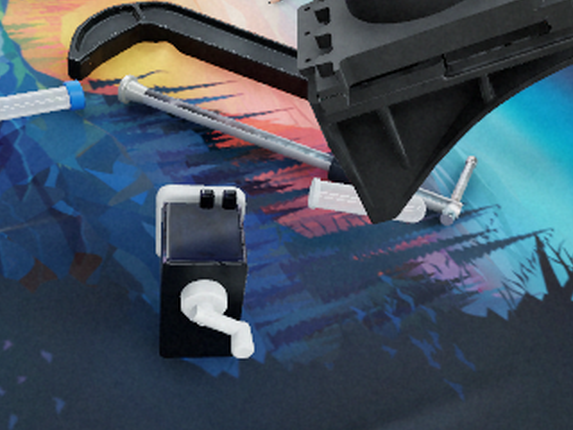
Question: Distance between point (67, 20) and point (25, 77) please
(in centimeters) No need to be exact. Tell me briefly.
Answer: Around 10 cm.

Question: Checking: how far is point (364, 90) from my camera right now? (in centimeters) No need to be exact. Tell me briefly.
Answer: Around 27 cm.

Question: Does point (425, 165) lie farther from the camera than point (99, 323)? True or false?
Answer: False

Question: Does point (226, 298) lie farther from the camera than point (464, 17)? True or false?
Answer: True

Question: What depth does the camera see point (67, 20) at? (in centimeters) No need to be exact. Tell me briefly.
Answer: 68 cm or so.

